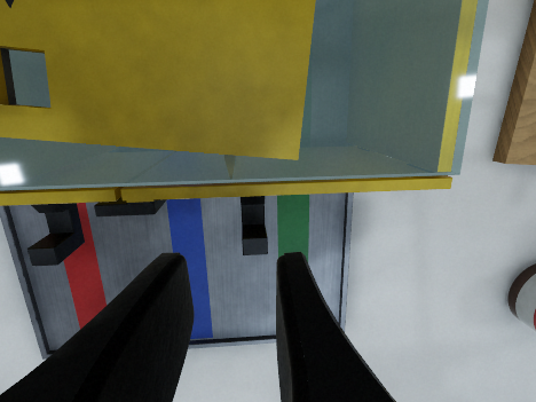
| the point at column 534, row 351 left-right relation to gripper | right |
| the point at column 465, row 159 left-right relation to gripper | right |
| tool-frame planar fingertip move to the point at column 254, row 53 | right by 0.6cm, up by 5.3cm |
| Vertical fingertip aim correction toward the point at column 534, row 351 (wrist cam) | down |
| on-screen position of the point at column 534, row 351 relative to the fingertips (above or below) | below |
